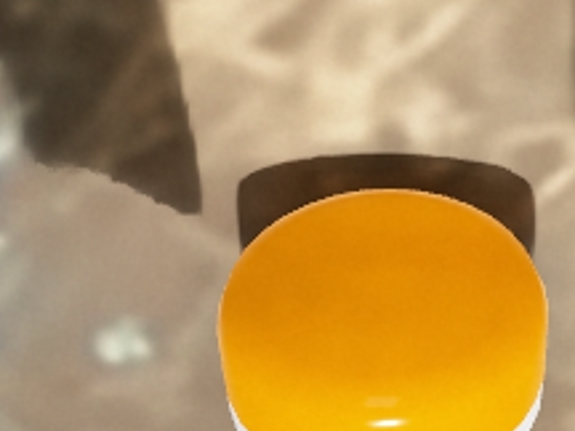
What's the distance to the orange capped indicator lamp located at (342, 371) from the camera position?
10.2 centimetres.
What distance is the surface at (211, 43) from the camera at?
11.6 centimetres.
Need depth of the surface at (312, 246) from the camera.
11.2 centimetres.
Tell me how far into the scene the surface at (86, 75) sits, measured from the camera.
11.9 centimetres.
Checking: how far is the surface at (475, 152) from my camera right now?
11.9 centimetres.
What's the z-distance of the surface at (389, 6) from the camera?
11.2 centimetres.
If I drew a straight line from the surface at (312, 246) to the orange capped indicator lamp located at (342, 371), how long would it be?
1.3 centimetres.
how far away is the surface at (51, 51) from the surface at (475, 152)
3.8 centimetres.
